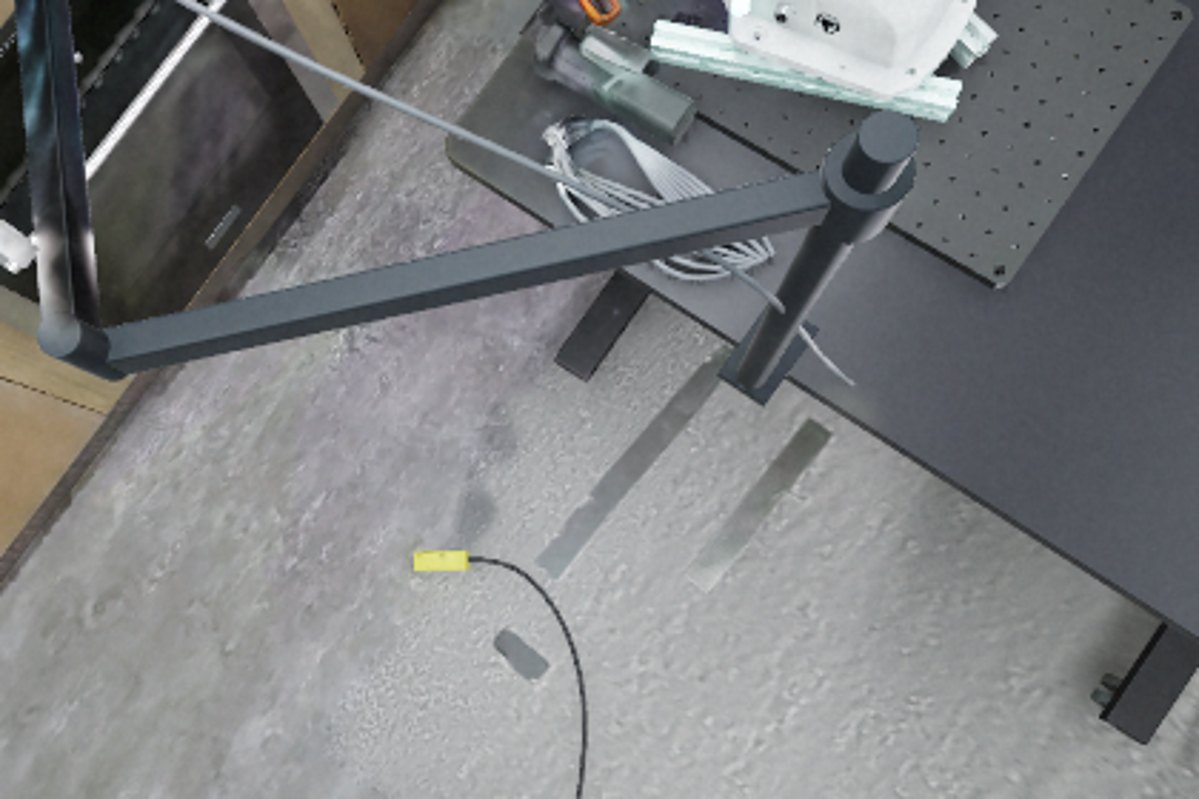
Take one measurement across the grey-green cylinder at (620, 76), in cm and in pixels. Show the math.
Actual size ≈ 15.8 cm
Edges: (545, 36), (693, 116)
Size in the image = sqrt((693 - 545)^2 + (116 - 36)^2) = 168 px
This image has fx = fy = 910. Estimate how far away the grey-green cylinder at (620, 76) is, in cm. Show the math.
Distance = focal length * actual size / size in the image = 910 * 15.8 / 168 = 85.6 cm
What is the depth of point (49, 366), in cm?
139.7
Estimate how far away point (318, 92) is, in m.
1.496
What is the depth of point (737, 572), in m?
1.510
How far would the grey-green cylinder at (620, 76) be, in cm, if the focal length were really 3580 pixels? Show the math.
Distance = focal length * actual size / size in the image = 3580 * 15.8 / 168 = 336.7 cm
